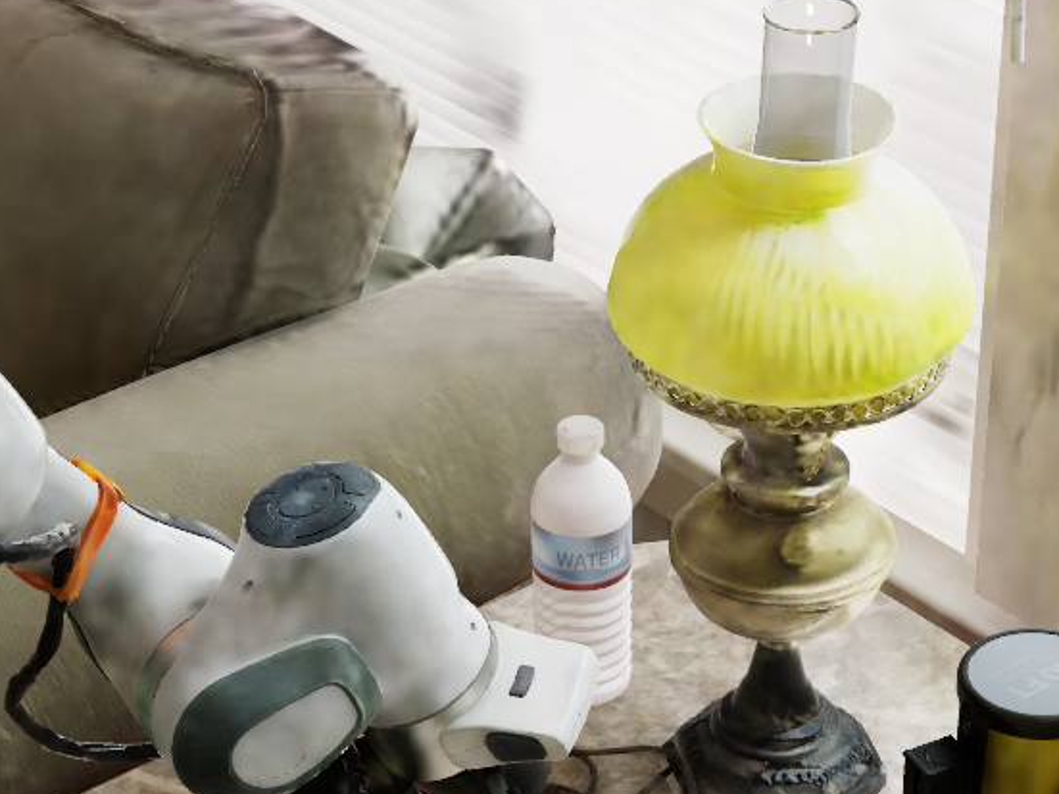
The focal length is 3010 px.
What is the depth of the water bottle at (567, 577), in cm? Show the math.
Actual size ≈ 6.2 cm
Opposite edges: (532, 577), (629, 577)
Size in pixels = 629 - 532 = 97 px
Distance = focal length * actual size / size in pixels = 3010 * 6.2 / 97 = 192.4 cm
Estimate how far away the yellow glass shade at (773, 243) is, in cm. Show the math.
Actual size ≈ 19.0 cm
Opposite edges: (621, 237), (966, 252)
Size in pixels = sqrt((966 - 621)^2 + (252 - 237)^2) = 345 px
Distance = focal length * actual size / size in pixels = 3010 * 19.0 / 345 = 165.8 cm
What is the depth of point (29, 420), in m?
1.390
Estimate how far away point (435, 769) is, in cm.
159.0
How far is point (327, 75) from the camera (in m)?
1.946
